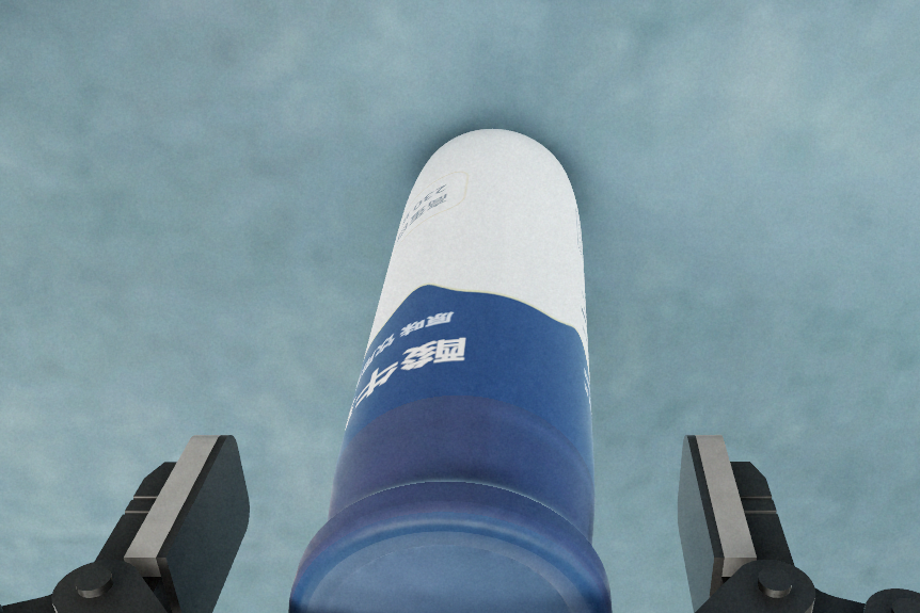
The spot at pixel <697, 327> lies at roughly 310 millimetres from the camera.
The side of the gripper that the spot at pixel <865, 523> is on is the right.
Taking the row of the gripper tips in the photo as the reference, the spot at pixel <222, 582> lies below it.
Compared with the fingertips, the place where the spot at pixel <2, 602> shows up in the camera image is lower.
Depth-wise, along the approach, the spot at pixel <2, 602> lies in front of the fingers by 122 millimetres.
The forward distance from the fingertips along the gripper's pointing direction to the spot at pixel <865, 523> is 124 millimetres.
